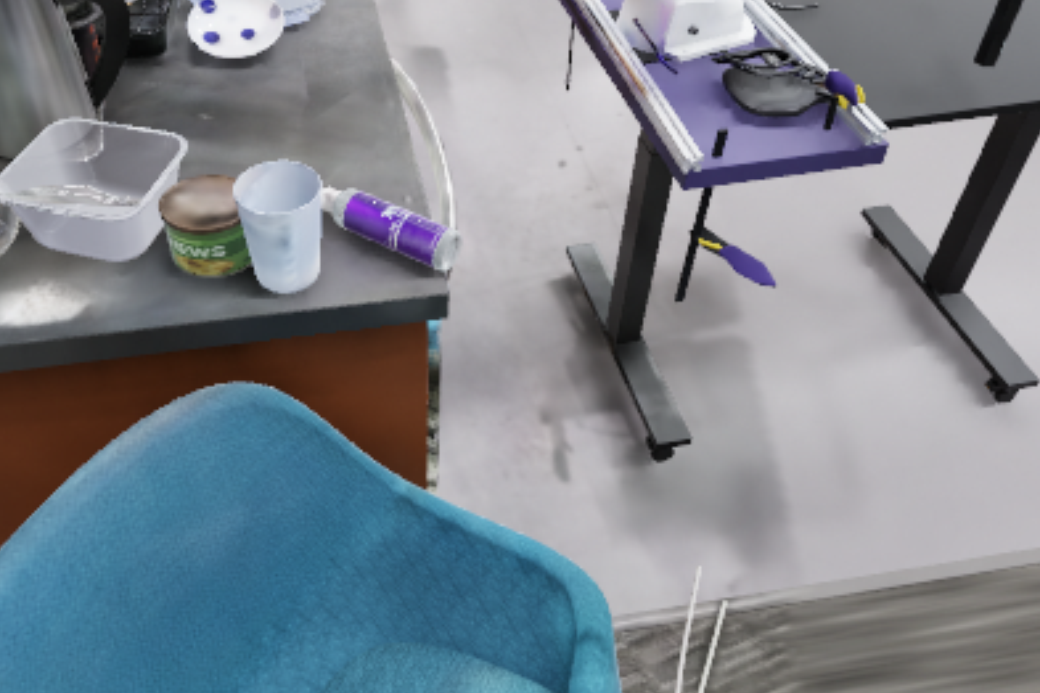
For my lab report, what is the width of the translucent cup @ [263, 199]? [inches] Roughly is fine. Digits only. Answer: 3
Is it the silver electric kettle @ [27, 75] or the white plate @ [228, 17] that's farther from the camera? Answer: white plate
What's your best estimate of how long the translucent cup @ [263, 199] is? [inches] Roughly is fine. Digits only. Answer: 5
